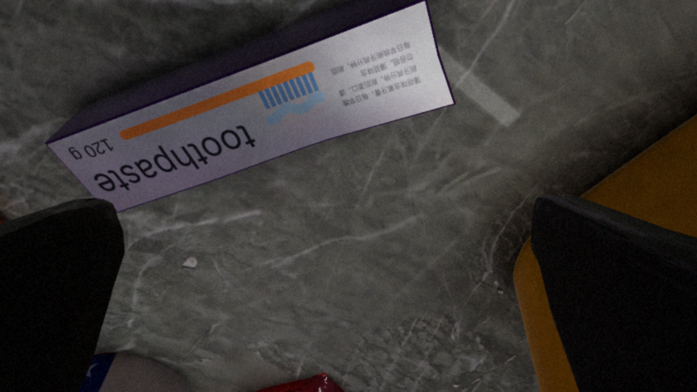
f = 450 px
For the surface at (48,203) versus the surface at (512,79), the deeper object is the surface at (48,203).
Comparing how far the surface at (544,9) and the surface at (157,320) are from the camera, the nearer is the surface at (544,9).
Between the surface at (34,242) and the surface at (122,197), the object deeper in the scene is the surface at (122,197).
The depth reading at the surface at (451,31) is 223 mm.
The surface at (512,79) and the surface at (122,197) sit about 214 mm from each other.
